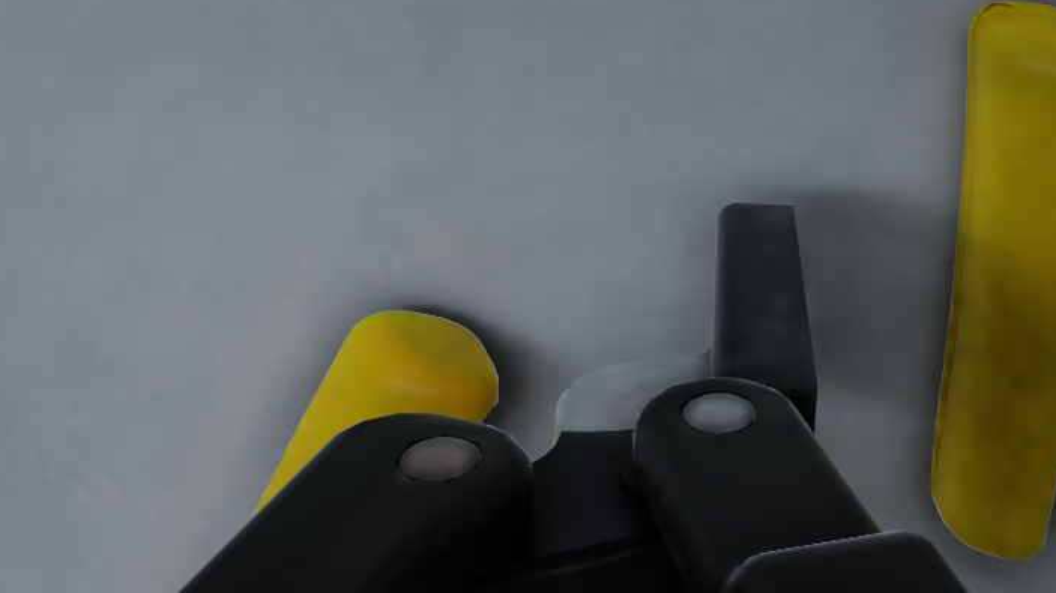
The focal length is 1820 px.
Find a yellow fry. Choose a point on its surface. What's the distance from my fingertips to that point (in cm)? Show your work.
Where the fingertips would meet: at (1023, 292), depth: about 17.0 cm
Yellow fry: at (1011, 152), depth: about 16.7 cm
Ahead = object depth - fingertip depth = 16.7 - 17.0 = -0.3 cm
Right of the fingertips: about -0.2 cm
Down from the fingertips: about -1.3 cm
Distance = sqrt(ahead^2 + right^2 + down^2) = sqrt((-0.3)^2 + (-0.2)^2 + (-1.3)^2) = 1.3 cm
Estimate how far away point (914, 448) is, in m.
0.18
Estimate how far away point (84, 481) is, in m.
0.18
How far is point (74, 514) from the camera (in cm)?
18.7
